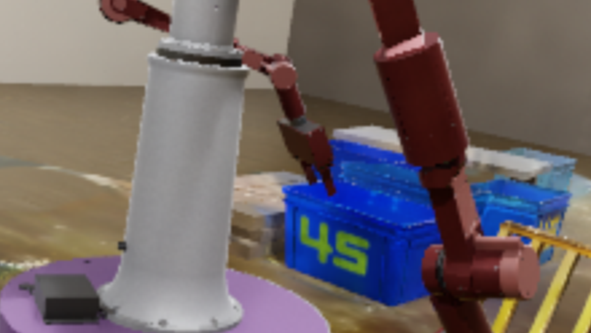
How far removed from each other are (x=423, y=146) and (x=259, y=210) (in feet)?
7.034

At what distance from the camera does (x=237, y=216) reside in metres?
2.827

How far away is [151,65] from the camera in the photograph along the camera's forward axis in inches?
51.20

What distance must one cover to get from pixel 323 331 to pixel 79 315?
410 mm

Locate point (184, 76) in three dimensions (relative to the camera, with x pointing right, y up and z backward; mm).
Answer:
(-167, 133, -1269)

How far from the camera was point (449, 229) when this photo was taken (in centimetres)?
80.1

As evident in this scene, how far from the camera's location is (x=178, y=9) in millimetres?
1292

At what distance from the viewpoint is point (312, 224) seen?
2.703m

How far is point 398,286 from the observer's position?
2560 mm

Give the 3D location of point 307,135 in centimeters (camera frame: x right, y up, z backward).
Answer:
(2.5, 6.5, -181.4)

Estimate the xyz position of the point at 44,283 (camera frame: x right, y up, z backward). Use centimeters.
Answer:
(-40.2, -18.6, -131.8)

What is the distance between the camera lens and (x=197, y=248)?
4.316 feet

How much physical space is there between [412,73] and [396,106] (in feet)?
0.117

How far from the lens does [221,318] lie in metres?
1.354

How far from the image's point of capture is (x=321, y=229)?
2686 mm

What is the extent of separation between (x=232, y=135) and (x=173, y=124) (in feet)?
0.320
